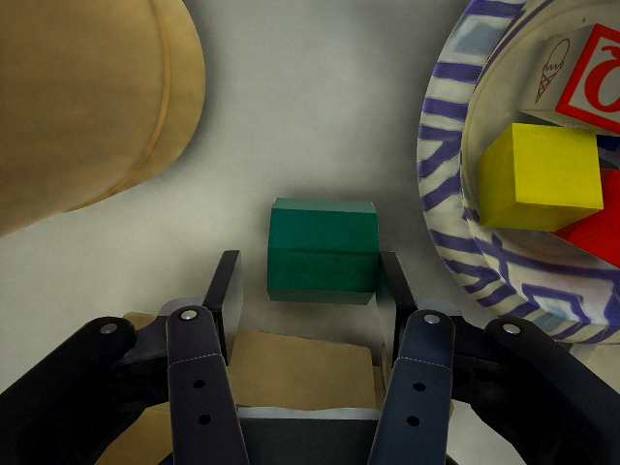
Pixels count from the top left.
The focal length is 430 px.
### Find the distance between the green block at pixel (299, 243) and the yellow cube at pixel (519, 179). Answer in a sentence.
The yellow cube at pixel (519, 179) lies at a distance from the green block at pixel (299, 243) of about 76 millimetres.

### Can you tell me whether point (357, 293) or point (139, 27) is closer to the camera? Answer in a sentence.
Of point (357, 293) and point (139, 27), the one in front from the camera's view is point (139, 27).

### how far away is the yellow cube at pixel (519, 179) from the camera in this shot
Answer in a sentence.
The range from the camera to the yellow cube at pixel (519, 179) is 143 millimetres.

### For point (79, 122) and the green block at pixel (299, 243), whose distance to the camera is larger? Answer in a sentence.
Between the green block at pixel (299, 243) and point (79, 122), the one that lies farther from the camera is the green block at pixel (299, 243).

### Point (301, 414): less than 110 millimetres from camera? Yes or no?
Yes

